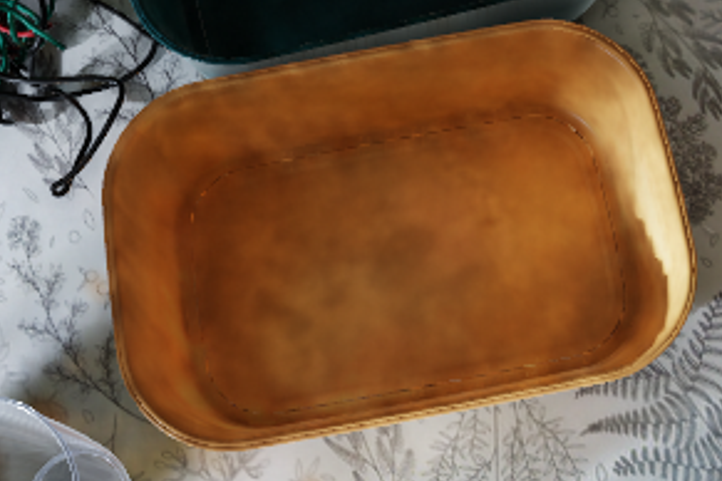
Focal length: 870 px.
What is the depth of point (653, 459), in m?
0.406
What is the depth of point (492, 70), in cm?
40.9
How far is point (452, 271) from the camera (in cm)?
42.5
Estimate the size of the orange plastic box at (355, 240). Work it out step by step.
True size ≈ 24.9 cm
Edges: (109, 287), (679, 180)
Size in the image = √((679 − 109)² + (287 − 180)²) = 580 px
